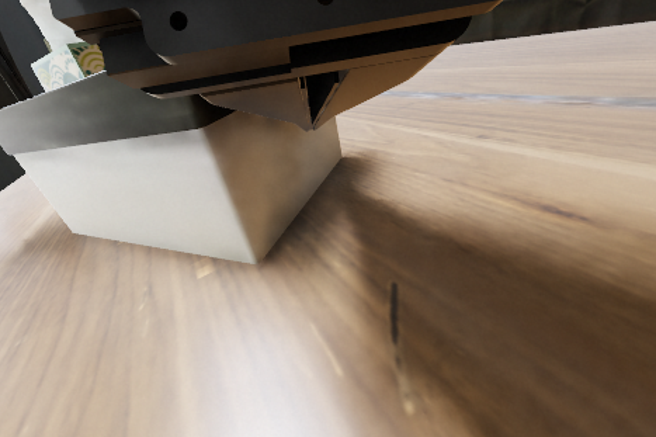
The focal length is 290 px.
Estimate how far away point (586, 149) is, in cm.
13.3
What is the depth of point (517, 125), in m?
0.172
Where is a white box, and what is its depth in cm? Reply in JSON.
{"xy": [101, 184], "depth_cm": 14.1}
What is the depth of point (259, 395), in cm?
7.4
